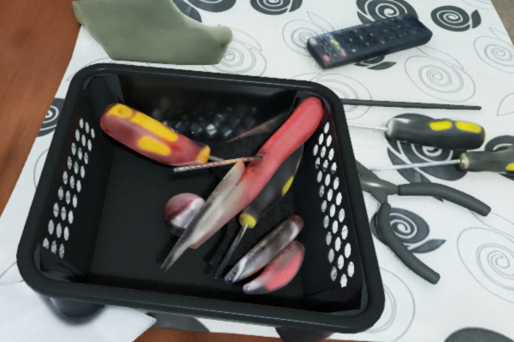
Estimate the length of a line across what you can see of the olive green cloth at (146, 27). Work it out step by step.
Physical span ≈ 14.1 cm
Endpoints: (84, 27), (229, 27)
Span in pixels = 229 − 84 = 145 px
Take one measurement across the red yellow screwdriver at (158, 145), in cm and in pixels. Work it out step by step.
Physical span ≈ 2.6 cm
Endpoints: (152, 158), (168, 126)
Span in pixels = √((168 − 152)² + (158 − 126)²) = 36 px
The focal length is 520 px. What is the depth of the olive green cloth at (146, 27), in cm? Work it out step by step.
Distance = focal length × physical span / span in pixels = 520 × 14.1 / 145 = 50.6 cm
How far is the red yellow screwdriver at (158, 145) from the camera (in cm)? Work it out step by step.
Distance = focal length × physical span / span in pixels = 520 × 2.6 / 36 = 37.6 cm
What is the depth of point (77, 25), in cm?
52.0
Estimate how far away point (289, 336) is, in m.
0.31
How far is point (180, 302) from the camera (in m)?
0.26
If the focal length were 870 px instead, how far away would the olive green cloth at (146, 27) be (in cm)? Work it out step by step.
Distance = focal length × physical span / span in pixels = 870 × 14.1 / 145 = 84.6 cm
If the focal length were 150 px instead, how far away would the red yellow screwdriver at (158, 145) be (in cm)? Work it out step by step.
Distance = focal length × physical span / span in pixels = 150 × 2.6 / 36 = 10.8 cm
